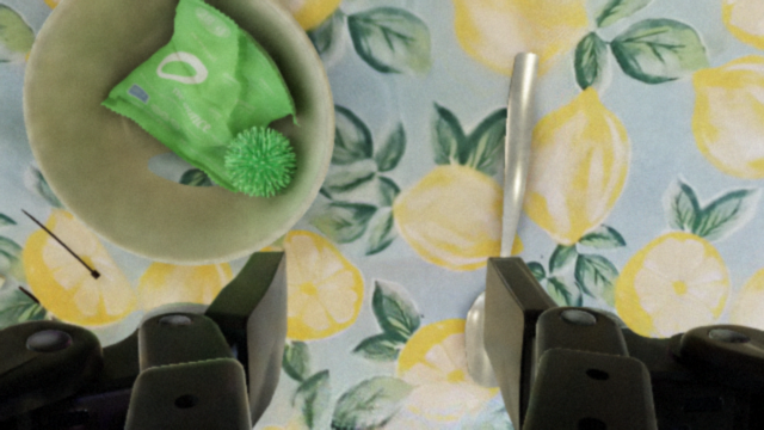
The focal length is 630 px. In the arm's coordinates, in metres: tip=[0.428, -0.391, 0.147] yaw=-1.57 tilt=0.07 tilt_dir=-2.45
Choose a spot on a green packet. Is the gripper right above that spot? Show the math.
Green packet: at (213, 77)
Going straight down, the gripper lands at: (365, 131)
Gap right in the picture ≈ -0.078 m
Gap up in the picture ≈ 0.034 m
Picture right, in the arm's axes = (cos(yaw), sin(yaw)) = (cos(-1.57), sin(-1.57)) = (0.001, -1.000)
Picture up, in the arm's axes = (-sin(yaw), cos(yaw)) = (1.000, 0.001)
Move = gap right × picture right + gap up × picture up = -0.078 × (0.001, -1.000) + 0.034 × (1.000, 0.001) = (0.034, 0.078) m
Goal = tip + move = (0.428, -0.391) + (0.034, 0.078) = (0.462, -0.313) m
Distance to move = √(0.034² + 0.078²) = 0.085 m
Lined up (within 0.02 m)? 0.085 ≥ 0.02, so no
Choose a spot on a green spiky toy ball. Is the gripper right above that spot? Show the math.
Green spiky toy ball: at (259, 151)
Going straight down, the gripper lands at: (365, 131)
Gap right in the picture ≈ -0.055 m
Gap up in the picture ≈ -0.002 m
Picture right, in the arm's axes = (cos(yaw), sin(yaw)) = (cos(-1.57), sin(-1.57)) = (0.001, -1.000)
Picture up, in the arm's axes = (-sin(yaw), cos(yaw)) = (1.000, 0.001)
Move = gap right × picture right + gap up × picture up = -0.055 × (0.001, -1.000) + (-0.002) × (1.000, 0.001) = (-0.002, 0.055) m
Goal = tip + move = (0.428, -0.391) + (-0.002, 0.055) = (0.426, -0.336) m
Distance to move = √((-0.002)² + 0.055²) = 0.055 m
Lined up (within 0.02 m)? 0.055 ≥ 0.02, so no
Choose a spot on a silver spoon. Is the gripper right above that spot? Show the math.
Silver spoon: at (525, 94)
Going straight down, the gripper lands at: (365, 131)
Gap right in the picture ≈ 0.094 m
Gap up in the picture ≈ 0.021 m
Picture right, in the arm's axes = (cos(yaw), sin(yaw)) = (cos(-1.57), sin(-1.57)) = (0.001, -1.000)
Picture up, in the arm's axes = (-sin(yaw), cos(yaw)) = (1.000, 0.001)
Move = gap right × picture right + gap up × picture up = 0.094 × (0.001, -1.000) + 0.021 × (1.000, 0.001) = (0.021, -0.094) m
Goal = tip + move = (0.428, -0.391) + (0.021, -0.094) = (0.449, -0.485) m
Distance to move = √(0.021² + (-0.094)²) = 0.096 m
Lined up (within 0.02 m)? 0.096 ≥ 0.02, so no
